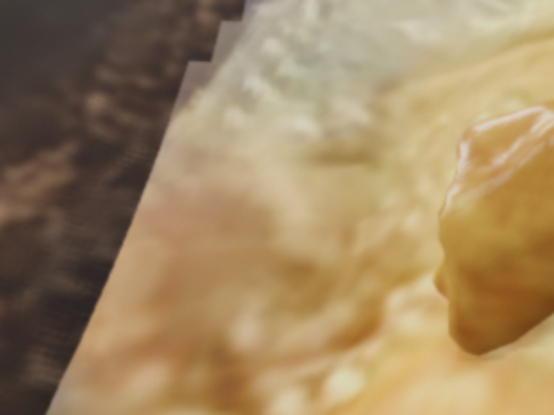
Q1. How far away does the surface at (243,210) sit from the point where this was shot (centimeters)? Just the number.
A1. 21.8

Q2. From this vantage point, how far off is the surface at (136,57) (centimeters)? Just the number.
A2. 27.6

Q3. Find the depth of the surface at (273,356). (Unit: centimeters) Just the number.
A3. 17.6

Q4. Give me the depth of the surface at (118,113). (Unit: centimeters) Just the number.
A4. 25.8

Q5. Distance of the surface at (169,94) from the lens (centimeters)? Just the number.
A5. 26.4

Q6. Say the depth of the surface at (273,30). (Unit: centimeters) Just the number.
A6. 27.8

